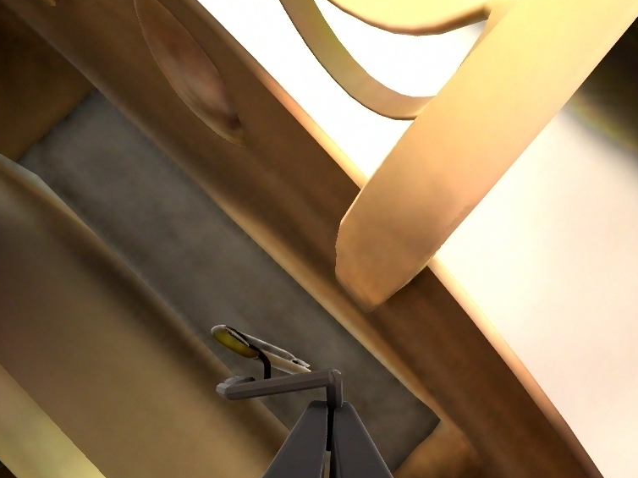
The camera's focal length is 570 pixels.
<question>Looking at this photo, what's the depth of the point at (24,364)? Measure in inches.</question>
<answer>That's 5.2 in.</answer>
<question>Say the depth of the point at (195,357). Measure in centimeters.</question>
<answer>It's about 28.2 cm away.</answer>
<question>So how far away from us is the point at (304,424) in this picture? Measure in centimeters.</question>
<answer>I'd estimate 9.5 cm.</answer>
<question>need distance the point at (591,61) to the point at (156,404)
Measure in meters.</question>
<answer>My estimate is 0.151 m.</answer>
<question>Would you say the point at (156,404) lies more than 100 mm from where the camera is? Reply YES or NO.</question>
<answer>YES</answer>
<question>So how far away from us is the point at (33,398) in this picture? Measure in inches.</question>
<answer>It's 4.8 in away.</answer>
